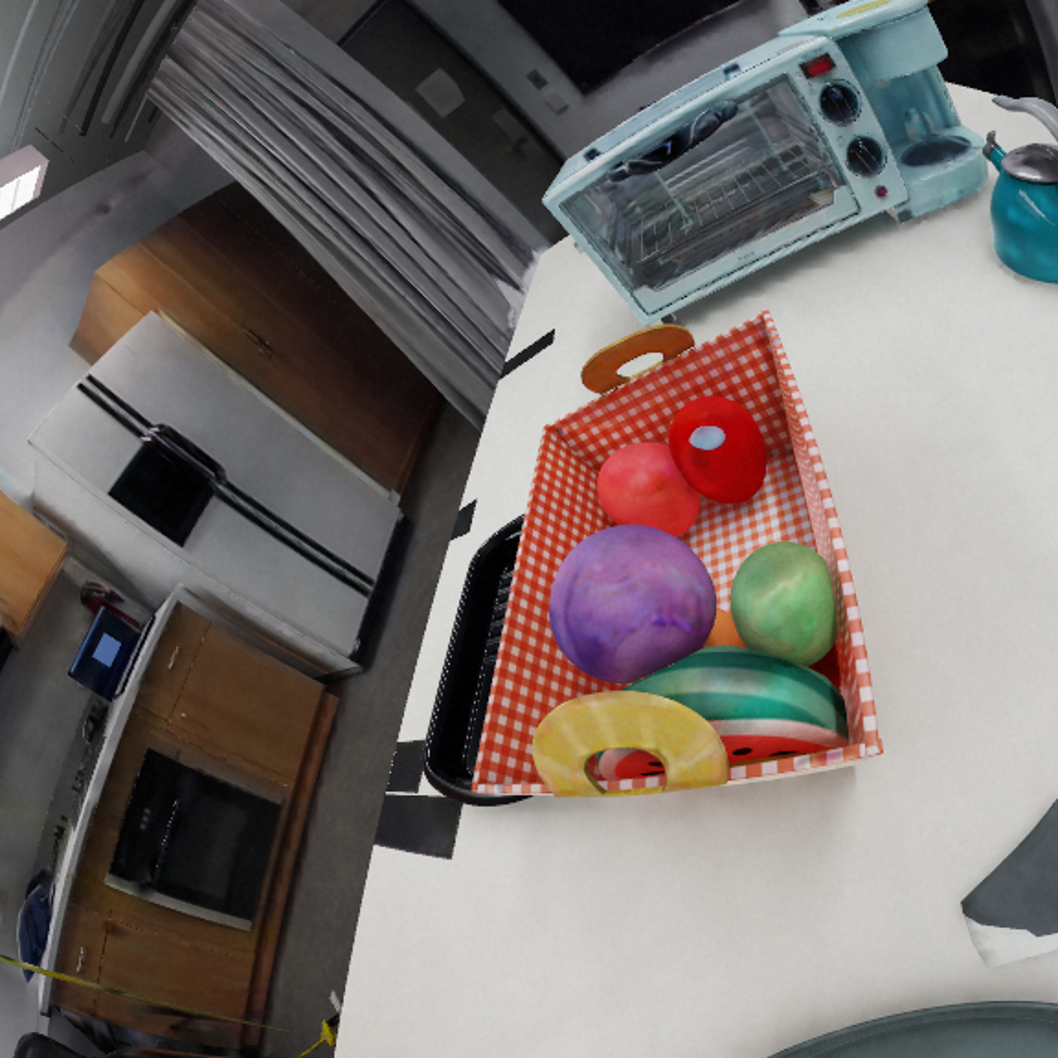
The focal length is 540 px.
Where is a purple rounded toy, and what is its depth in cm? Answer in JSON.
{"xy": [629, 629], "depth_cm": 20.8}
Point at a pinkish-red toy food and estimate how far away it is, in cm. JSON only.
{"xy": [638, 496], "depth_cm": 32.5}
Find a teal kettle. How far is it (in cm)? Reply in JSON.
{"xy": [1036, 245], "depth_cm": 22.8}
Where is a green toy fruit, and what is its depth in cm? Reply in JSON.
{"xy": [794, 614], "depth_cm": 18.0}
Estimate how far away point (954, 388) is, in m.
0.273
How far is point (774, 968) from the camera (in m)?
0.170
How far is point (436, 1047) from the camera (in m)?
0.231
